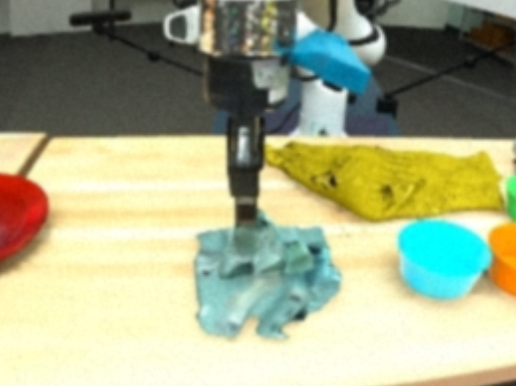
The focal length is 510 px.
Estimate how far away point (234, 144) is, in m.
0.44
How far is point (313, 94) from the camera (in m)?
1.18
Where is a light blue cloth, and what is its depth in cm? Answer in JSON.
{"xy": [299, 277], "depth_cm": 59.6}
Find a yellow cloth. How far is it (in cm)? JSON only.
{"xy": [463, 184], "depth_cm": 80.0}
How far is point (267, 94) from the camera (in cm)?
42.7
